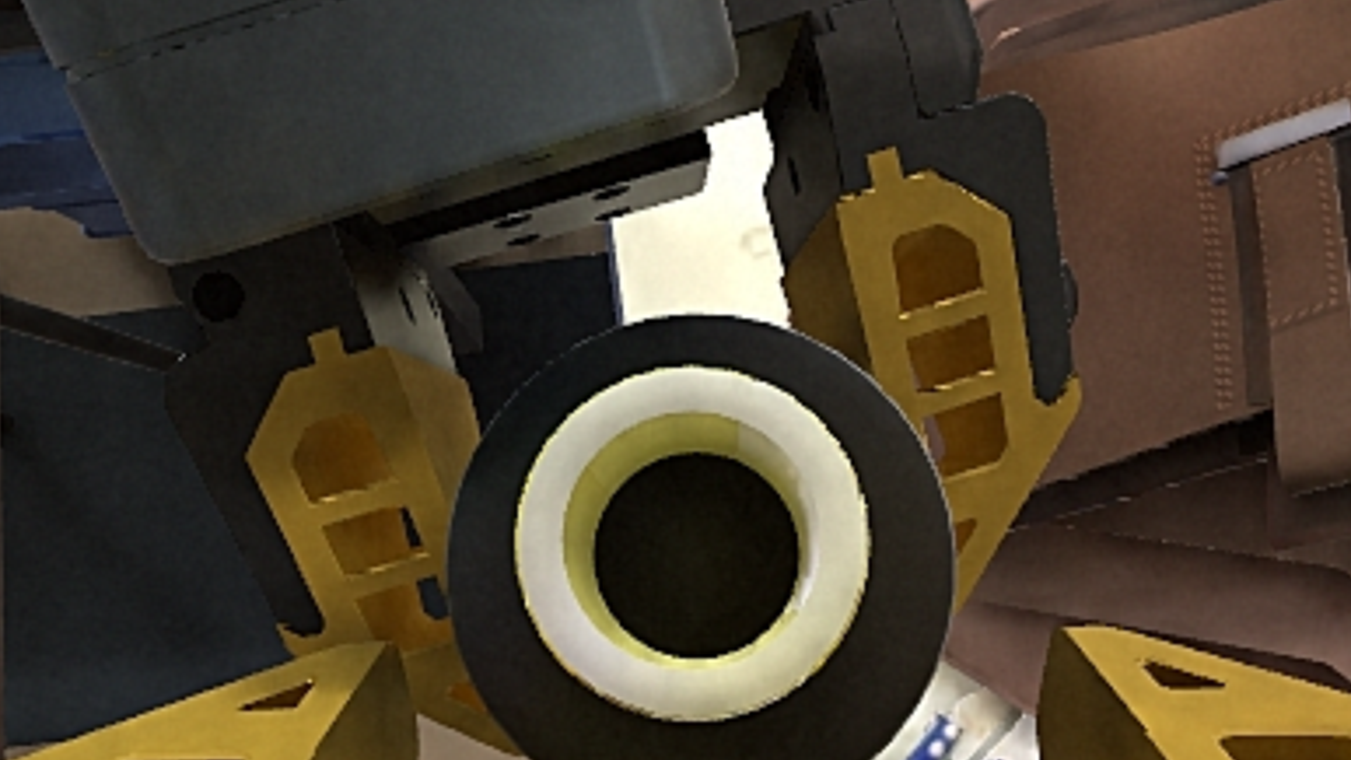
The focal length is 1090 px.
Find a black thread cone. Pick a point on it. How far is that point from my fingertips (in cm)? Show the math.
Where the fingertips would meet: pixel (723, 669), depth ≈ 9.9 cm
Black thread cone: pixel (621, 565), depth ≈ 7.4 cm
Ahead = object depth - fingertip depth = 7.4 - 9.9 = -2.5 cm
Right of the fingertips ≈ -0.8 cm
Down from the fingertips ≈ -1.2 cm
Total distance = √(ahead² + right² + down²) = √((-2.5)² + (-0.8)² + (-1.2)²) = 2.9 cm
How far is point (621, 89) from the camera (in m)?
0.067
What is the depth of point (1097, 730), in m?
0.085
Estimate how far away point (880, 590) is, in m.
0.074
